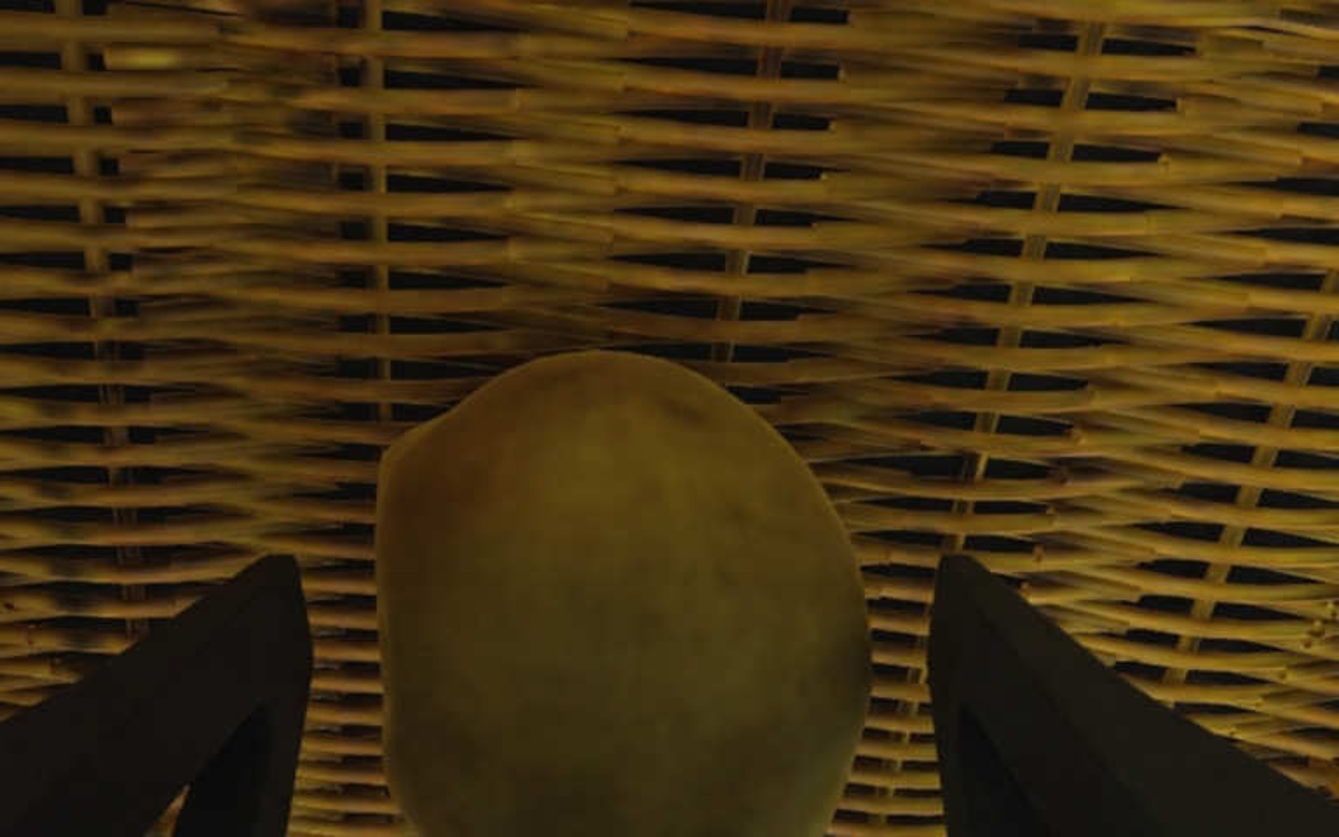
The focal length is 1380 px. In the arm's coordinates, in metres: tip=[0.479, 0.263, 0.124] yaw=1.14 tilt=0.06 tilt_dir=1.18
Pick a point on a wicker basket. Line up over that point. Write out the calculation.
Wicker basket: at (197, 220)
Where the gripper would land: (612, 458)
Error right in the image: about -0.042 m
Error up in the image: about 0.029 m
Image right, in the arm's axes = (cos(yaw), sin(yaw)) = (cos(1.14), sin(1.14)) = (0.418, 0.909)
Image up, in the arm's axes = (-sin(yaw), cos(yaw)) = (-0.909, 0.418)
Move = error right * image right + error up * image up = -0.042 * (0.418, 0.909) + 0.029 * (-0.909, 0.418) = (-0.044, -0.026) m
New position = tip + move = (0.479, 0.263) + (-0.044, -0.026) = (0.435, 0.237) m
Length of the move = sqrt((-0.044)^2 + (-0.026)^2) = 0.051 m
Already lined up (within 0.02 m)? 0.051 >= 0.02, so no
